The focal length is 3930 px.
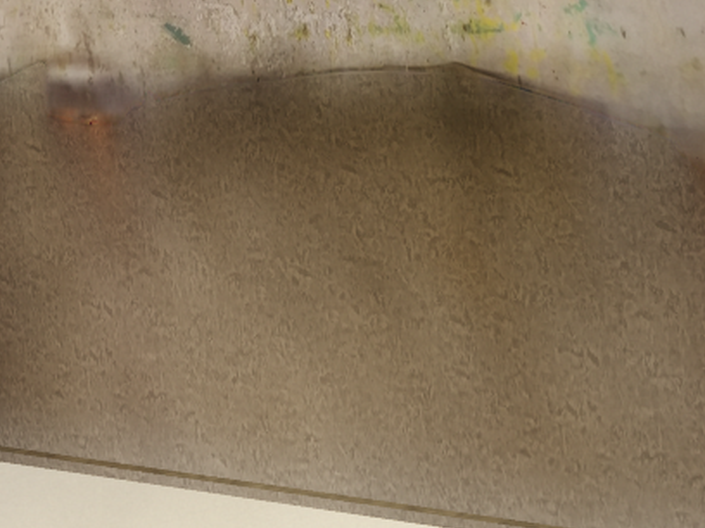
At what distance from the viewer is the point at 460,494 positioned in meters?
4.094

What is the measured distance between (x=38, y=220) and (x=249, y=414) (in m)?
0.393

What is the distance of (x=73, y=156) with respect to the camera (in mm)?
4466

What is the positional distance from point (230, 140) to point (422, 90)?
1.066 ft

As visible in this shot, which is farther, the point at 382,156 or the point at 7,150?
the point at 7,150

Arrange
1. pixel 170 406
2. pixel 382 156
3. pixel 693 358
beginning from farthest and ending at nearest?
1. pixel 170 406
2. pixel 382 156
3. pixel 693 358

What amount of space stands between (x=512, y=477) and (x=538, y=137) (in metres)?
0.371

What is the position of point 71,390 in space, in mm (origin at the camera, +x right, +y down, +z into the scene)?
(-326, 147, 4565)

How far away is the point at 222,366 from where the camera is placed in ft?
14.263

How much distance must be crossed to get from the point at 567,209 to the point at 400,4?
0.292m

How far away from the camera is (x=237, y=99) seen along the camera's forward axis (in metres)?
4.229

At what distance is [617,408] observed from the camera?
389.0 centimetres

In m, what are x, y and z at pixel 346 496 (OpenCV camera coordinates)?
(-0.007, 0.250, 4.232)

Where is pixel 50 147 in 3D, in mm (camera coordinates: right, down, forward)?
(-344, -133, 4494)

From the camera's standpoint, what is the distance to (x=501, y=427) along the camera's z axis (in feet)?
13.201

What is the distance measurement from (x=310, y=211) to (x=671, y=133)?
0.555 meters

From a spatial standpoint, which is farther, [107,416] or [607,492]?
[107,416]

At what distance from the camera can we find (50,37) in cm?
444.8

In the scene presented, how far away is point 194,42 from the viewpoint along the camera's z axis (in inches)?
167.77

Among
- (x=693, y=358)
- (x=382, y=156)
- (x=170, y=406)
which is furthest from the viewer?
(x=170, y=406)

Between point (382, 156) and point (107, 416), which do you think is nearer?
point (382, 156)

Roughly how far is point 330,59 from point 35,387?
720 millimetres

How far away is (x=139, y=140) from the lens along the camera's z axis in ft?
14.342
